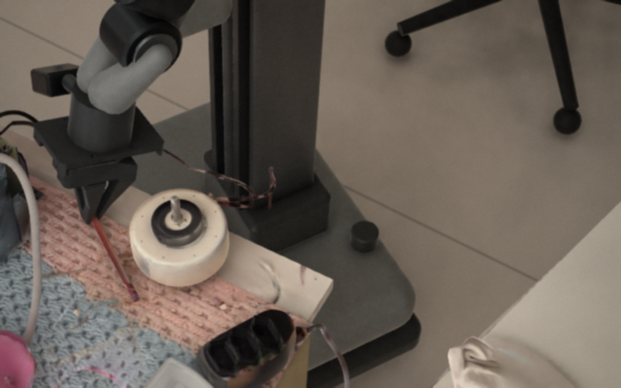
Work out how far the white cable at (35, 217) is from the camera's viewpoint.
1.15 m
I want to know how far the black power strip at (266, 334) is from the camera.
1.20 m
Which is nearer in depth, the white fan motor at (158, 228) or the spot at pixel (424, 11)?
the white fan motor at (158, 228)
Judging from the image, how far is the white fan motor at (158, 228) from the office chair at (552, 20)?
1.31 m
